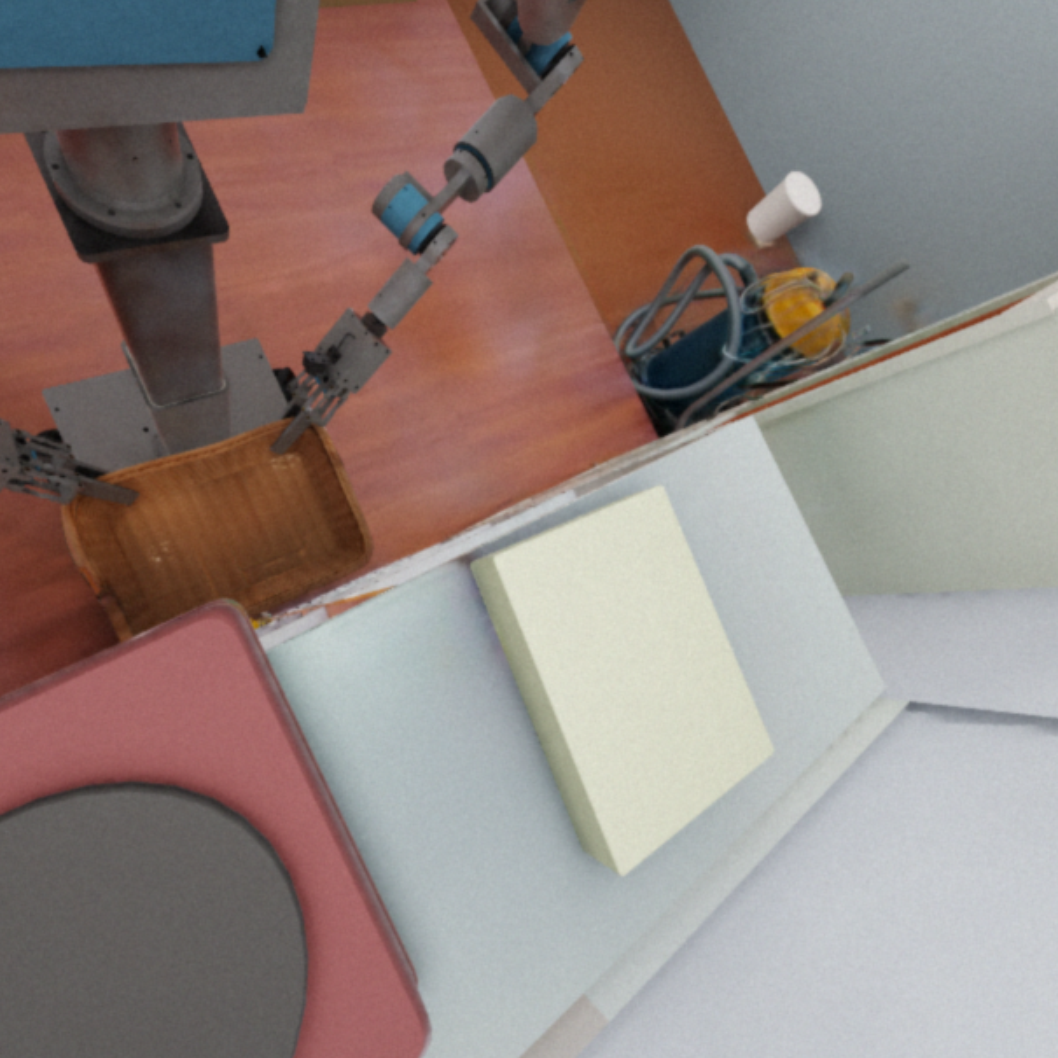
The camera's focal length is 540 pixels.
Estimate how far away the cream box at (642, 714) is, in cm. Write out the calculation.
Physical span ≈ 22.2 cm
Opposite edges: (562, 523), (688, 823)
Span in pixels = √((688 − 562)² + (823 − 523)²) = 325 px
Distance = focal length × physical span / span in pixels = 540 × 22.2 / 325 = 36.9 cm
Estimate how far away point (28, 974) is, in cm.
21.8
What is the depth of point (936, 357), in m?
0.60
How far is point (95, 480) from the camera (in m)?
0.68
